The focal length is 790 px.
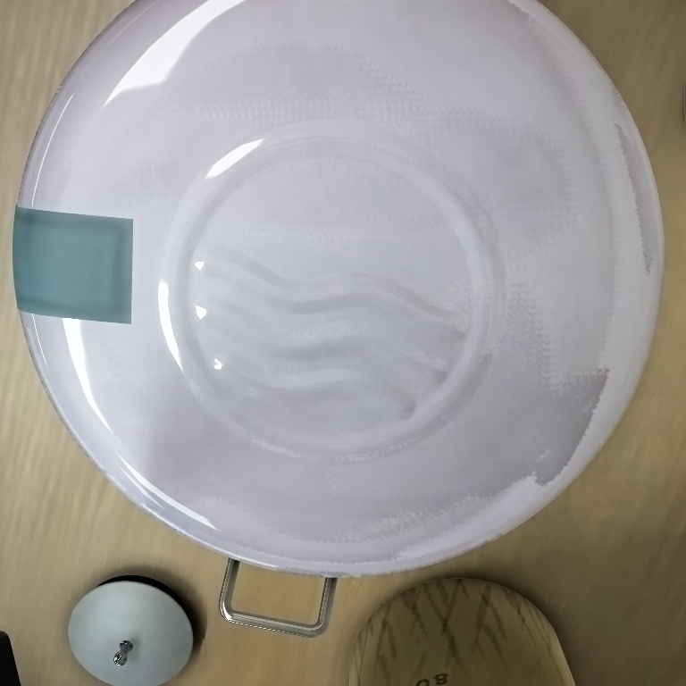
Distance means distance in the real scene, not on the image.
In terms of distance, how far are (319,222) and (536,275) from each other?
1.21 inches

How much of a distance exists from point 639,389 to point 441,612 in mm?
111

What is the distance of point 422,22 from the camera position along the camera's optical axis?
101 millimetres

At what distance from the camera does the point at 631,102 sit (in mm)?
265

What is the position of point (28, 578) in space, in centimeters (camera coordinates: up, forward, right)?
(-9.6, 32.1, -12.9)

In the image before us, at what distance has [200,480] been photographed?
4.65 inches

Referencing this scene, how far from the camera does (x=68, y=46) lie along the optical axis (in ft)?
0.86

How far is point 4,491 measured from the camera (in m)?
0.31

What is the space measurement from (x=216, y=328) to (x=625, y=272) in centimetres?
5.7

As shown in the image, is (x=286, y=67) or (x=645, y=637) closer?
(x=286, y=67)

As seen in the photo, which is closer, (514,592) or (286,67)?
(286,67)

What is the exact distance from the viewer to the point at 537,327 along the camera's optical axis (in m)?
0.11

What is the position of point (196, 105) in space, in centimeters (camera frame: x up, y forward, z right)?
(3.2, 10.5, -2.0)

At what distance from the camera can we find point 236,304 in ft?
0.36

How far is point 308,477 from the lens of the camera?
11.7 centimetres

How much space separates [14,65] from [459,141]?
21.6cm

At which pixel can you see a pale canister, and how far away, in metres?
(355, 378), 0.113 metres
